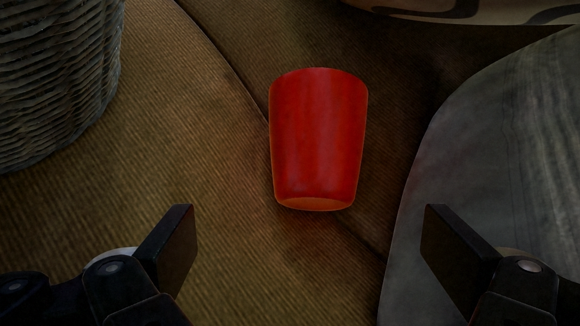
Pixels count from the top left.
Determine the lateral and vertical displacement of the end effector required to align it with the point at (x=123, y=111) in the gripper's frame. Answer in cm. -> 12.5 cm left, 2.5 cm up
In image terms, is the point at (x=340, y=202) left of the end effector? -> no
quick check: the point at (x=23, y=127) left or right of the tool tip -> left
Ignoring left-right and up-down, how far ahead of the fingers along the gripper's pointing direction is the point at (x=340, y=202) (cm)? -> 8.1 cm
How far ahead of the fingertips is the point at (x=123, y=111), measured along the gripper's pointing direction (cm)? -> 11.0 cm
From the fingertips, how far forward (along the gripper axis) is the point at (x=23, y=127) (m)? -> 0.047 m
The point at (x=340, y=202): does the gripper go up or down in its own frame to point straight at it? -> down
